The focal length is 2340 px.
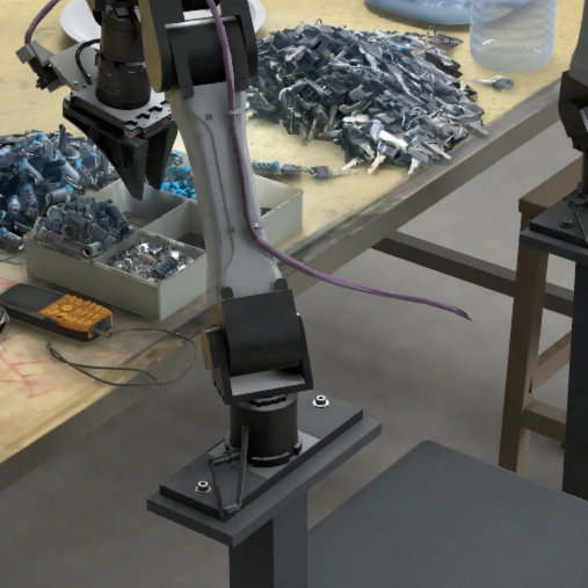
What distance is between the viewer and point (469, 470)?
2.62 metres

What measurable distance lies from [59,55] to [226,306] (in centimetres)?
50.5

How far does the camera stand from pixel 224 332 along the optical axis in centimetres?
205.9

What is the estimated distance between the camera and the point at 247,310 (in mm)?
2058

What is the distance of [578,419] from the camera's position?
2.67m

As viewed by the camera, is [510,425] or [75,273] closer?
[75,273]

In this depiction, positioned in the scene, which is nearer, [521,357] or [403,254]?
[521,357]

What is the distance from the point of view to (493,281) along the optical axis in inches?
148.51

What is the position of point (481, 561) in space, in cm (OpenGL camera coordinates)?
(19.9, -28.3, -247.2)

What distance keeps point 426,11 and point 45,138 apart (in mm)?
603

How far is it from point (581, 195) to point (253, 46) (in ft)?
1.88

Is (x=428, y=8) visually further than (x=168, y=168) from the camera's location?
Yes

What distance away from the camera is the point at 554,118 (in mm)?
2816

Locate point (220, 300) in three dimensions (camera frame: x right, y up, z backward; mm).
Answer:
(-64, -6, -2054)

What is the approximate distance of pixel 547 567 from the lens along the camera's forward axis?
2.46 meters

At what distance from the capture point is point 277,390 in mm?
2075

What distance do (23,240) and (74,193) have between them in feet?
0.35
